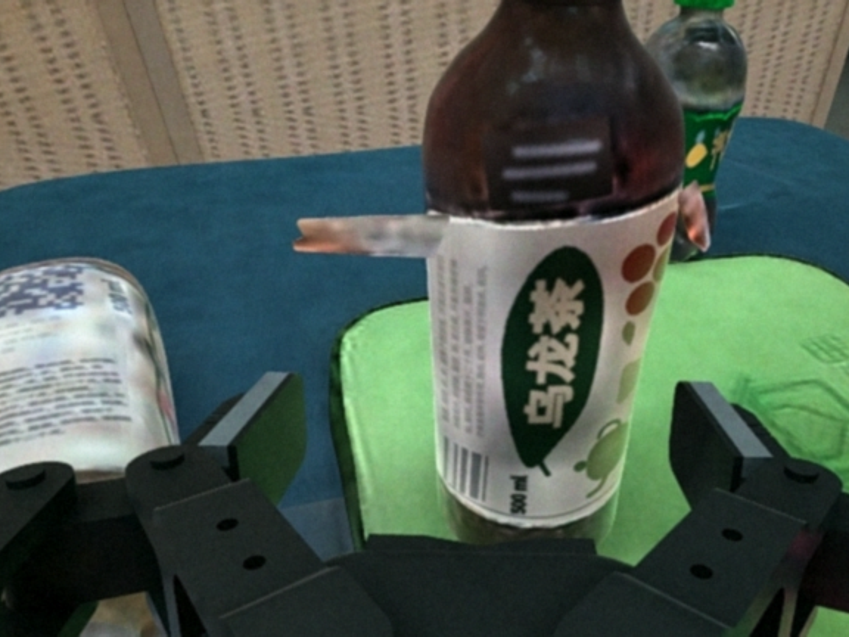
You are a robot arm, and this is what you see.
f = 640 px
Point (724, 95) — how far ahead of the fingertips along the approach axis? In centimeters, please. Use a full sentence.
In the gripper's forward direction, the gap from the tips to point (724, 95) measures 21.1cm.

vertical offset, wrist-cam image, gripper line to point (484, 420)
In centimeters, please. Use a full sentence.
According to the wrist camera, point (484, 420) sits relative to the claw's center line at 1.4cm down.

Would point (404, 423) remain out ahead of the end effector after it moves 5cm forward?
yes

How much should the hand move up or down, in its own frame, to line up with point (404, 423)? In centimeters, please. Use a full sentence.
To line the gripper up with point (404, 423) in its own frame, it must move 5.6cm down.

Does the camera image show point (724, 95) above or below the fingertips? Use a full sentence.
Point (724, 95) appears above the fingertips in the camera image.

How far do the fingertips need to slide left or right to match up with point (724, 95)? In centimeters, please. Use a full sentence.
Seen from the wrist camera, point (724, 95) is offset from the fingertips by 11.9cm to the right.

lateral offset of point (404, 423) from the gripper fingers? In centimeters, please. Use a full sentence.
The sideways correction needed to align the end effector with point (404, 423) is 3.7cm to the left.

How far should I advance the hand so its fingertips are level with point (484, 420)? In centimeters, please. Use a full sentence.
The along-axis distance from the fingertips to point (484, 420) works out to 2.0cm.

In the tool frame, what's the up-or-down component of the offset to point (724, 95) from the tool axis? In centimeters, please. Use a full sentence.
The up/down move of the end effector in its own frame that lines it up with point (724, 95) is 7.9cm up.

